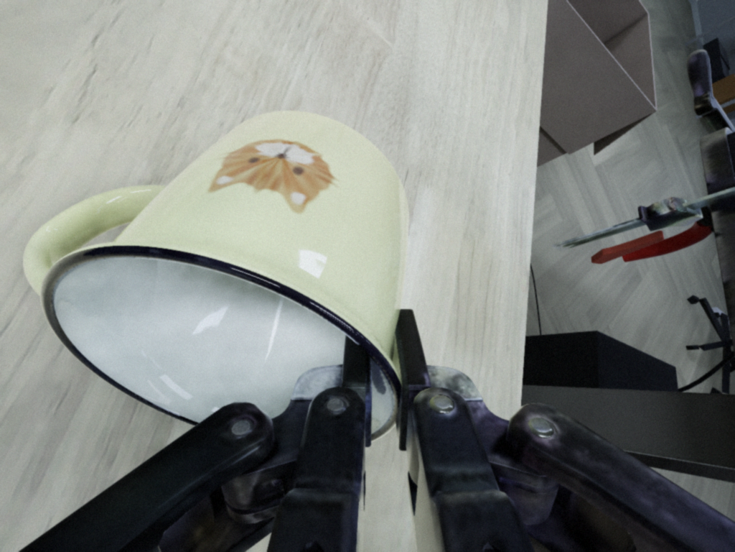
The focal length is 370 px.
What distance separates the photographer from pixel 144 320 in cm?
12.2

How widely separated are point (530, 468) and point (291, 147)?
9.7cm

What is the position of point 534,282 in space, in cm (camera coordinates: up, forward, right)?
(-2.8, 151.5, 68.6)

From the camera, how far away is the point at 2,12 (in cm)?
16.0

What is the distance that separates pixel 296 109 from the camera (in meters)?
0.23

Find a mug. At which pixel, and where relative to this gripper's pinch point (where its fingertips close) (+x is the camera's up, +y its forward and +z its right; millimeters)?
[185, 313], offset (5, 16, -73)

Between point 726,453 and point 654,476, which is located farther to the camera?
point 726,453

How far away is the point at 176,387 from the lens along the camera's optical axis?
130mm

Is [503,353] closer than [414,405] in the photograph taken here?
No

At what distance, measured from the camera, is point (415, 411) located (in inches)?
2.99

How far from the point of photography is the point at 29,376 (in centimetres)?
14.2

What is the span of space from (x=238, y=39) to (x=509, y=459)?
0.832ft

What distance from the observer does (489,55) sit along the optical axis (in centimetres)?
37.1

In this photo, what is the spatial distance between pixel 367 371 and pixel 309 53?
23.7 centimetres

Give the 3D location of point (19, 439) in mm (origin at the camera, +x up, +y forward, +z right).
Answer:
(-61, 137, -129)

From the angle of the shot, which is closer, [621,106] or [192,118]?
[192,118]

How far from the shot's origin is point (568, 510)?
7.6 cm

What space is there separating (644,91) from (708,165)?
1205 millimetres
